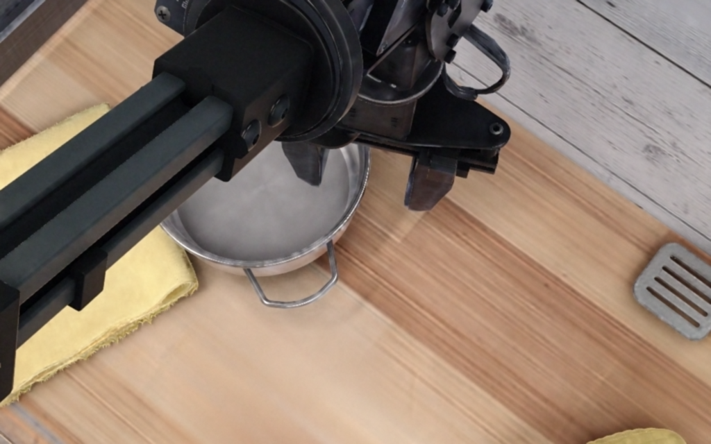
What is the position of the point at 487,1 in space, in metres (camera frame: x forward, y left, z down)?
(0.441, -0.046, -0.076)

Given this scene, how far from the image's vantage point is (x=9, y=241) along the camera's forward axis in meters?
0.256

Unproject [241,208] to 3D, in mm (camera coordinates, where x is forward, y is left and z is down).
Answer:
(578, 52, -6)

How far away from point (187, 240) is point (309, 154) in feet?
0.233

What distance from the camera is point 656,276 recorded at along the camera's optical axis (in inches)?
21.90

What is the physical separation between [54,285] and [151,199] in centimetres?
3.5

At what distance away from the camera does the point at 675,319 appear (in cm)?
54.9

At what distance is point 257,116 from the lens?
0.307 meters

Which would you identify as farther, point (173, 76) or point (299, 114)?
point (299, 114)

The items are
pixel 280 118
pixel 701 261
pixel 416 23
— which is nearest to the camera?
pixel 280 118

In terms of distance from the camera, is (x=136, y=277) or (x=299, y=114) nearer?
(x=299, y=114)

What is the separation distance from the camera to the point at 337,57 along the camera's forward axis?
0.319 meters

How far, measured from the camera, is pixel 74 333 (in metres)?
0.555

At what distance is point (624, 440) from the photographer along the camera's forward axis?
0.504 m

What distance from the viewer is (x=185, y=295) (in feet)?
1.843

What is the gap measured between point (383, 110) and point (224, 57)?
16.6 centimetres

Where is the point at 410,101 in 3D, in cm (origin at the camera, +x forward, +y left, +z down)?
(44.7, -1.9, -4.2)

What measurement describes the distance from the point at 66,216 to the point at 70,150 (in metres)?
0.021

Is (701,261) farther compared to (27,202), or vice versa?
(701,261)

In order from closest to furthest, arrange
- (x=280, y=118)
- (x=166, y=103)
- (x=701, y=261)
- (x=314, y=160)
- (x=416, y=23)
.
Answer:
1. (x=166, y=103)
2. (x=280, y=118)
3. (x=416, y=23)
4. (x=314, y=160)
5. (x=701, y=261)

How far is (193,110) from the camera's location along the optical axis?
292mm

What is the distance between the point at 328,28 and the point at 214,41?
2.8 cm

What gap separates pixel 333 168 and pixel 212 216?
0.193 ft
